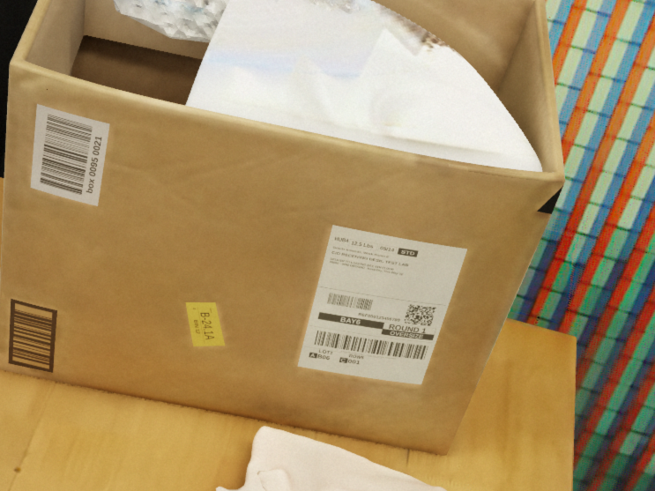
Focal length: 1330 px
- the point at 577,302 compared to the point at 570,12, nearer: the point at 570,12
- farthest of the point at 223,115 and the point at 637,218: the point at 637,218
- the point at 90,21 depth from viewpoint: 115 centimetres
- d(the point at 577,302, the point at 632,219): 14 centimetres
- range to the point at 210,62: 96 centimetres
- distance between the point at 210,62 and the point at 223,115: 7 centimetres
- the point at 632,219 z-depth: 149 centimetres
